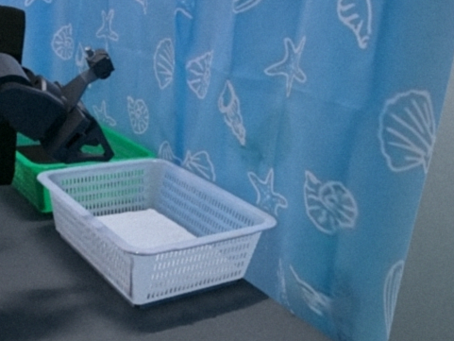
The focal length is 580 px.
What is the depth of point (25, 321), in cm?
74.3
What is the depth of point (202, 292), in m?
0.853
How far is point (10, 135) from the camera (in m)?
0.877
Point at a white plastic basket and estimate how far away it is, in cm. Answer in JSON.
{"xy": [137, 263], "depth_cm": 75.4}
